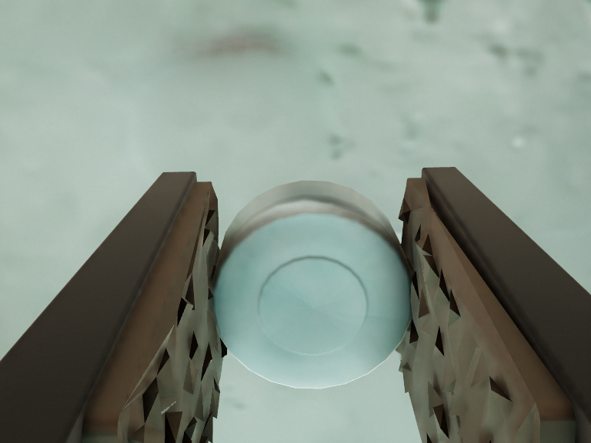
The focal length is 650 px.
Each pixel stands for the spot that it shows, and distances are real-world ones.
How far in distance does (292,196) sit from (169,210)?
14 millimetres

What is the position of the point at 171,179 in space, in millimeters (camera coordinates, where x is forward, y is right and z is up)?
(74, -14, 5)

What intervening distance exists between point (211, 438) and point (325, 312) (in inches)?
0.70

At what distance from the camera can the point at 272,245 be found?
0.069m

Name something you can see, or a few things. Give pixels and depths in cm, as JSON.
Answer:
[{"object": "round cap", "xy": [311, 261], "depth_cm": 6.9}]

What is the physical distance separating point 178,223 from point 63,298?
0.018 metres

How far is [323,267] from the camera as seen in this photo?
2.73 inches

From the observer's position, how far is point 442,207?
0.067 metres

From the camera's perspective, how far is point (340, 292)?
70mm

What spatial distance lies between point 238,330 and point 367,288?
15 millimetres

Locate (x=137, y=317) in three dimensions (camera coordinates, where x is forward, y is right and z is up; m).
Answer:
(0.046, -0.011, -0.007)

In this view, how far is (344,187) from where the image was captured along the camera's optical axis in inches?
3.02

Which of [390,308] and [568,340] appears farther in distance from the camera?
[390,308]

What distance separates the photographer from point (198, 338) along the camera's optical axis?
0.205 feet

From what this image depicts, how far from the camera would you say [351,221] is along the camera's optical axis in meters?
0.068

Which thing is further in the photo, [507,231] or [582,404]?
[507,231]

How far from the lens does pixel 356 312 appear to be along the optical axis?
71mm
